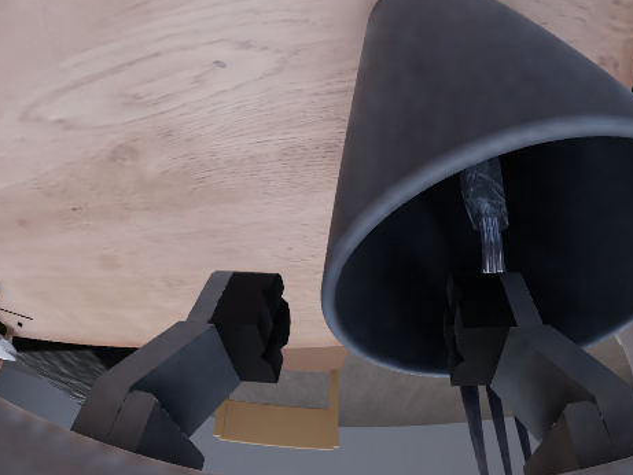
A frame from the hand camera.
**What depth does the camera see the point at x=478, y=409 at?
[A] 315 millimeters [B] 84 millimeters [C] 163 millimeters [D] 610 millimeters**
[B]

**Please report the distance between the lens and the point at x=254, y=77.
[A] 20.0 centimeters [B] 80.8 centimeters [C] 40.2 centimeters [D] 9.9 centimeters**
[A]

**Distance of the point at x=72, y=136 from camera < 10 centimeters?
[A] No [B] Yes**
[A]

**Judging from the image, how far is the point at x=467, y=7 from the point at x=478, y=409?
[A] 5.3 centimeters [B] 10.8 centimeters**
[B]

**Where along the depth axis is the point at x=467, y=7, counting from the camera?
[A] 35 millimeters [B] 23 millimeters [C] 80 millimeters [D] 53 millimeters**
[C]

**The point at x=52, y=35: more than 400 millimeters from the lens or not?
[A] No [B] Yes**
[A]

